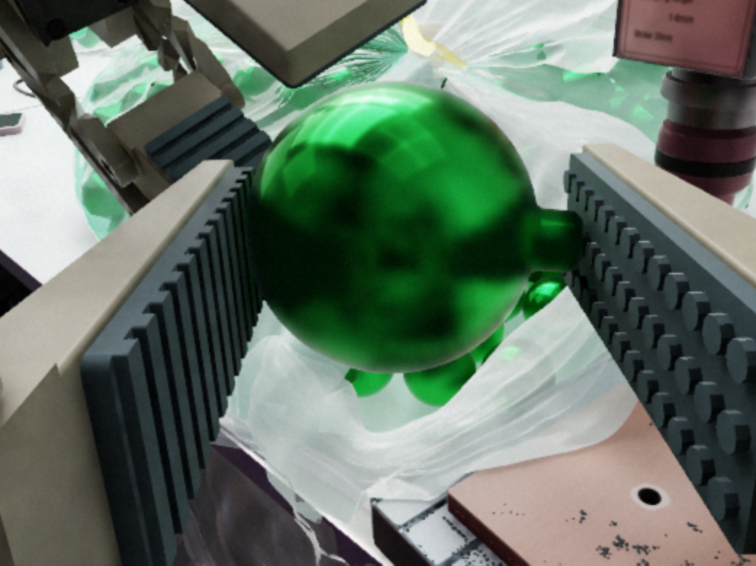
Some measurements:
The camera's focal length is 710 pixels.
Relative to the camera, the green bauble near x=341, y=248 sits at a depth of 7.7 centimetres.
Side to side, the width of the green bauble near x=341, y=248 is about 3.5 centimetres.
